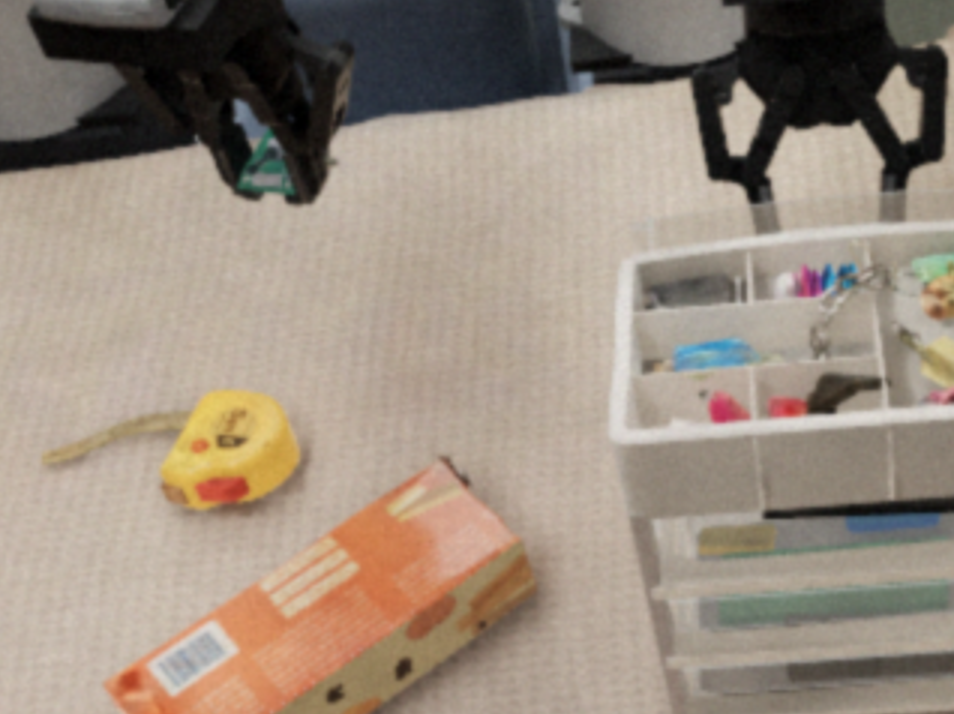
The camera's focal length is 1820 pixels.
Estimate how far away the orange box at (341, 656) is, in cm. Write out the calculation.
Real size: about 9.5 cm
Edges: (279, 568), (377, 706)
Size in pixels = sqrt((377 - 279)^2 + (706 - 568)^2) = 169 px
Depth = focal length * real size / size in pixels = 1820 * 9.5 / 169 = 102.3 cm
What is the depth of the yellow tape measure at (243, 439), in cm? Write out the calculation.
Real size: about 8.0 cm
Edges: (203, 509), (269, 396)
Size in pixels = sqrt((269 - 203)^2 + (509 - 396)^2) = 131 px
Depth = focal length * real size / size in pixels = 1820 * 8.0 / 131 = 111.1 cm
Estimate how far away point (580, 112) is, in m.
1.321
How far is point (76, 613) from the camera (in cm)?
107.6
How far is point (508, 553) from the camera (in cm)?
100.4
